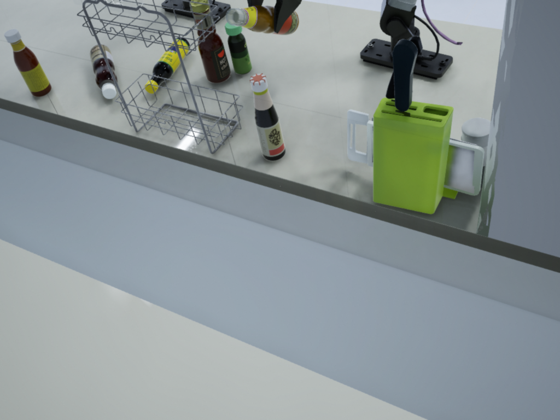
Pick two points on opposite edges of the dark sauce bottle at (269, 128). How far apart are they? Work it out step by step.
Real size ≈ 4.6 cm
Edge pixels: (257, 131), (280, 126)
Size in the image = sqrt((280 - 257)^2 + (131 - 126)^2) = 24 px
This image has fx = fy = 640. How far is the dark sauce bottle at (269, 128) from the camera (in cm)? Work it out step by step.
Distance from the camera = focal length * real size / size in the image = 640 * 4.6 / 24 = 122.7 cm
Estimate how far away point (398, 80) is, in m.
0.948
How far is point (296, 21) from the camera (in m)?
1.354
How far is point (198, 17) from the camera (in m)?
1.370
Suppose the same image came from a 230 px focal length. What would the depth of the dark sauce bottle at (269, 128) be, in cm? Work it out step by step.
Distance from the camera = focal length * real size / size in the image = 230 * 4.6 / 24 = 44.1 cm
